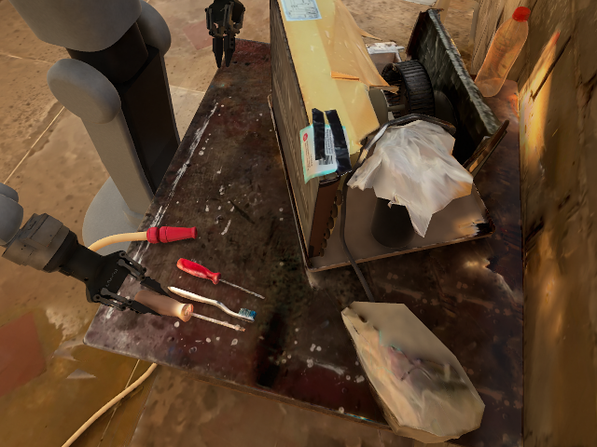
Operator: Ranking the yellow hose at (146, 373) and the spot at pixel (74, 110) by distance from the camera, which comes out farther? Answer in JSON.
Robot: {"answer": "yellow hose at (146, 373)"}
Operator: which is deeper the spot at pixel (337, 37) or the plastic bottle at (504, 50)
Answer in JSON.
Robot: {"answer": "plastic bottle at (504, 50)"}
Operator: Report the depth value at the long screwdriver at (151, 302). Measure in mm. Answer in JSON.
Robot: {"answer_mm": 701}
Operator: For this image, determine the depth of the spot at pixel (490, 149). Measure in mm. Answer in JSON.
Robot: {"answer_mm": 598}
